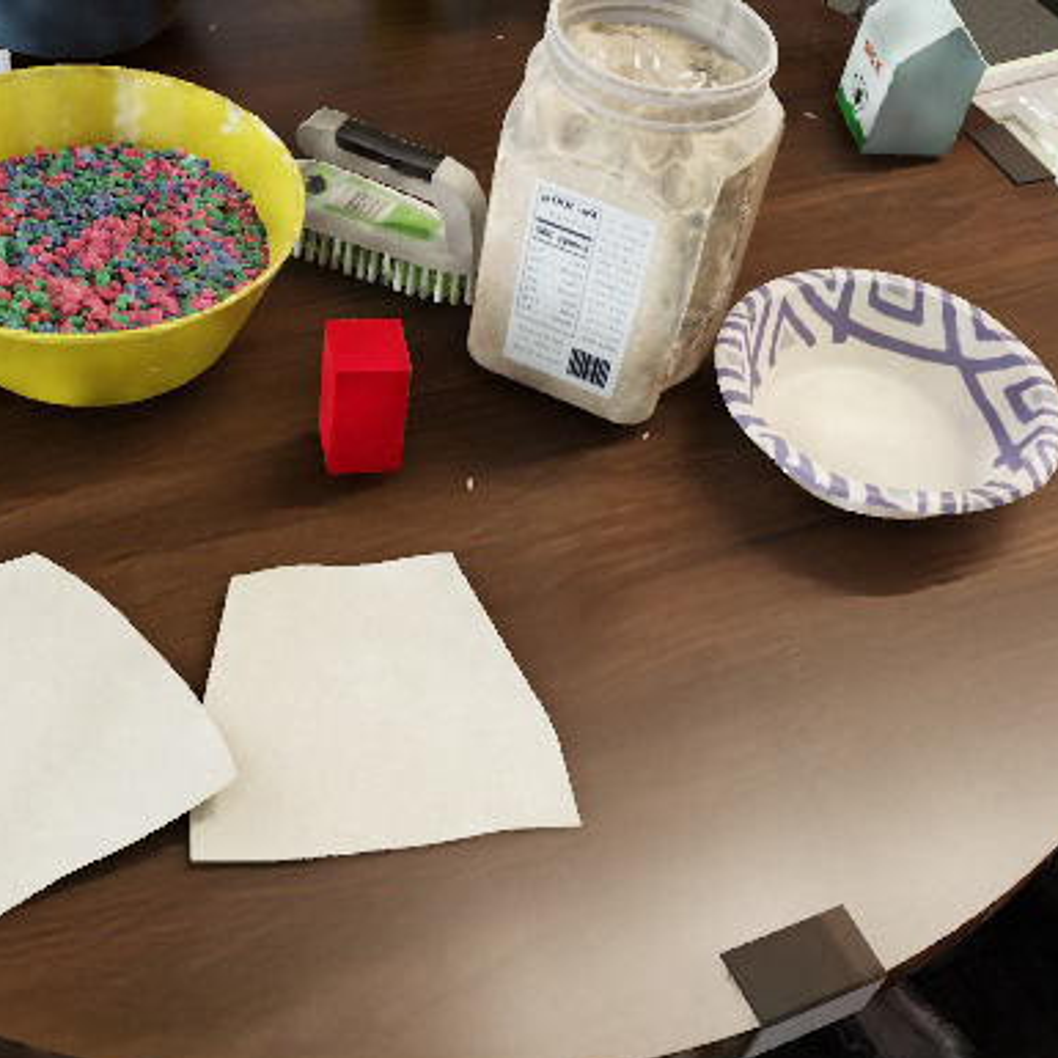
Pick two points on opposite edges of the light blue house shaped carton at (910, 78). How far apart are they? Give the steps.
Physical size ≈ 6.9 cm
Edges: (849, 56), (972, 101)
Size in pixels = √((972 − 849)² + (101 − 56)²) = 131 px
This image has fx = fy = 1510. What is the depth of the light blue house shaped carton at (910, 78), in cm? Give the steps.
Depth = focal length × physical size ÷ size in pixels = 1510 × 6.9 ÷ 131 = 79.5 cm
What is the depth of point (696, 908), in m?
0.508
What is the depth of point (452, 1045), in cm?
46.8
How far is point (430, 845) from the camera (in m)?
0.511
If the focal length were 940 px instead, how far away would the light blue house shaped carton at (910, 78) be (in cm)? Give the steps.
Depth = focal length × physical size ÷ size in pixels = 940 × 6.9 ÷ 131 = 49.5 cm
